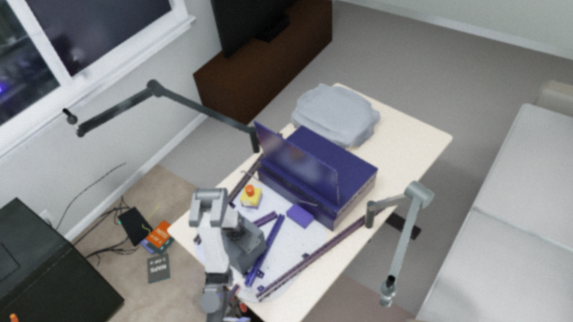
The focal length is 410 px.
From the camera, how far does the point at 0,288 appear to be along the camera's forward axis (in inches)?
70.23

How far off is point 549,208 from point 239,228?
5.284ft

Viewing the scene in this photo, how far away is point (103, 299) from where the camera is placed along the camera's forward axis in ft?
7.50

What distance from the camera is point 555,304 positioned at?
178.0 centimetres

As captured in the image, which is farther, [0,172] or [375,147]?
[0,172]

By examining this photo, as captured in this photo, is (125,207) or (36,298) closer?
(36,298)

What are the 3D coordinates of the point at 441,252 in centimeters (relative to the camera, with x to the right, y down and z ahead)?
(92.1, 54.8, 248.0)

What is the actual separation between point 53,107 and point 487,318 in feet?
8.03

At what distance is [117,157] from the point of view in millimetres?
2882

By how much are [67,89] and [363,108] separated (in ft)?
5.51

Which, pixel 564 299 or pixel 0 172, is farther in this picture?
pixel 0 172

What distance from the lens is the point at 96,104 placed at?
8.414ft

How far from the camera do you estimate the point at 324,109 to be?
6.588 ft

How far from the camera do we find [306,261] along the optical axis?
5.174 feet

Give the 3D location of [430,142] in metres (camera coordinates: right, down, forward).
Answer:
(0.676, -0.087, 1.951)

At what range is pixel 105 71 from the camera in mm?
2501

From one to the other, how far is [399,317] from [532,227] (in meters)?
0.82

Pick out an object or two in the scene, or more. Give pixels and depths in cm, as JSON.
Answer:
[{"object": "dark blue box", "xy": [305, 148], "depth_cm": 182.0}]
